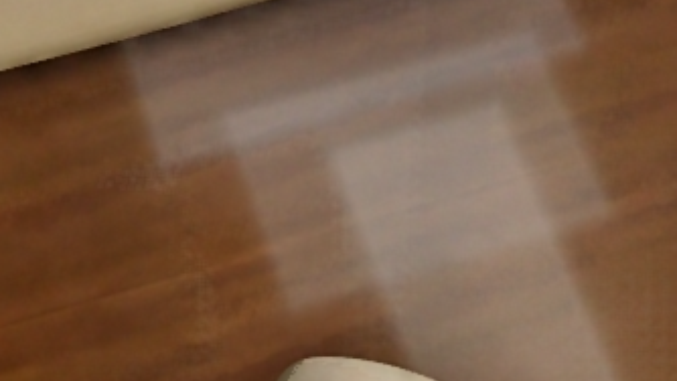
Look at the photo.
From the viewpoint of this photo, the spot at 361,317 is 5.3 in away.
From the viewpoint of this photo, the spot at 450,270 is 5.4 in away.
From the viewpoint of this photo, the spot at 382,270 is 5.4 in away.
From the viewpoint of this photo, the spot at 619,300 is 5.4 in away.
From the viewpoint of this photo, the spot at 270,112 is 5.7 in away.
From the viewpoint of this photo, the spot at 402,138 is 5.7 in away.
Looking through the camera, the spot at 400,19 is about 5.9 in away.
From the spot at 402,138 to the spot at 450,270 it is 0.6 in.
